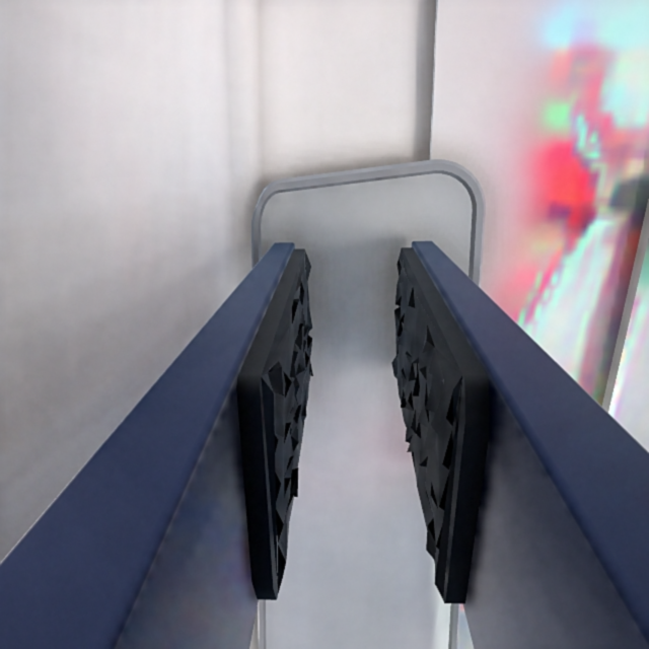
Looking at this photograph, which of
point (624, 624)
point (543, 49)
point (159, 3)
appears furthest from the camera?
point (543, 49)

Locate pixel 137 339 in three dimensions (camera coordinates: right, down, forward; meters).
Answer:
(-0.024, 0.002, 0.064)

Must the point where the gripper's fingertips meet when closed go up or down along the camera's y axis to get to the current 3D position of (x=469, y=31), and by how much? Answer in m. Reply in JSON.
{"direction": "up", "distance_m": 0.048}

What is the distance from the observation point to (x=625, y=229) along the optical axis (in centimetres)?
9.5

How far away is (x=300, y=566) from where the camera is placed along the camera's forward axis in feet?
0.41

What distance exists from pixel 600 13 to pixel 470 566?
0.09 meters

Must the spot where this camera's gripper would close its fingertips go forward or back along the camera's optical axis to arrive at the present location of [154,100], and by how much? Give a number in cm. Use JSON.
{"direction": "back", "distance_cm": 2.9}

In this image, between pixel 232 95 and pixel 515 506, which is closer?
pixel 515 506

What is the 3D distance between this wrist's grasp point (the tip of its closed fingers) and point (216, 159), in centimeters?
3.6

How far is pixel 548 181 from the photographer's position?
93 mm

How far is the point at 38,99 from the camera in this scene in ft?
0.14

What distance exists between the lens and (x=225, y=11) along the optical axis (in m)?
0.08

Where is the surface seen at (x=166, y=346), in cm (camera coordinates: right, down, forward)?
(-2.3, 0.3, 7.2)

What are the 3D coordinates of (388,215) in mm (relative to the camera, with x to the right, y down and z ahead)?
(12, -20, 92)

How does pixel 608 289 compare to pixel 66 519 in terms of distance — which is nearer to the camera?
pixel 66 519

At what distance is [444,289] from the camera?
0.06m

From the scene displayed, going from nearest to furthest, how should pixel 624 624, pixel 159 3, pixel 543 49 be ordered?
pixel 624 624 < pixel 159 3 < pixel 543 49

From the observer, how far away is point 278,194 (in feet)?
0.30

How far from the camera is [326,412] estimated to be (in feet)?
0.35

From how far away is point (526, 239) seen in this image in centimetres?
9.7

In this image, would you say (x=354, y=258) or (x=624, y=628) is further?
(x=354, y=258)

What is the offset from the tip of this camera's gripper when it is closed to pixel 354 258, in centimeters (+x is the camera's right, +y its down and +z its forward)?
(0.0, -1.1, 0.3)

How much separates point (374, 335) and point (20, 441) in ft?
0.22

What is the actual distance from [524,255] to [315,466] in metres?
0.06

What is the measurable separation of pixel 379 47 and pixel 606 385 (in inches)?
3.25
